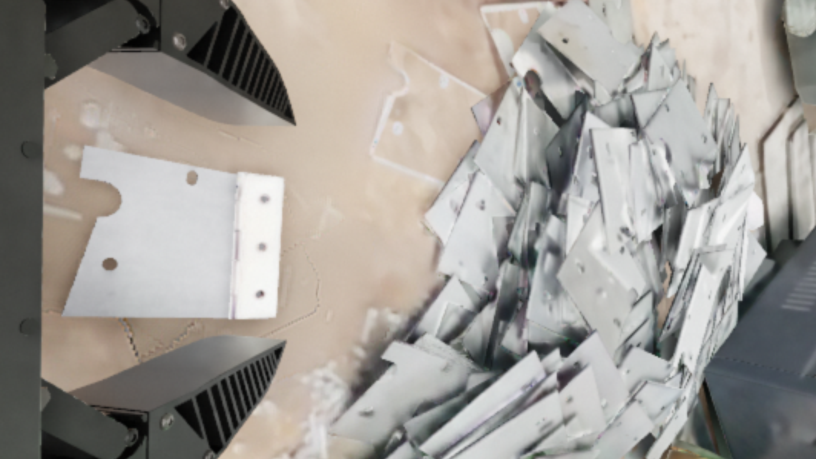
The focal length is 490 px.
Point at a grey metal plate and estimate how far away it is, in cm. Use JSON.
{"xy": [167, 241], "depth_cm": 18.1}
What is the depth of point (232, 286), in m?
0.19
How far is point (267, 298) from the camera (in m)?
0.20
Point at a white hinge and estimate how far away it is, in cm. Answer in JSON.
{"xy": [263, 223], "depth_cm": 19.9}
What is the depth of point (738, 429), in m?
0.43
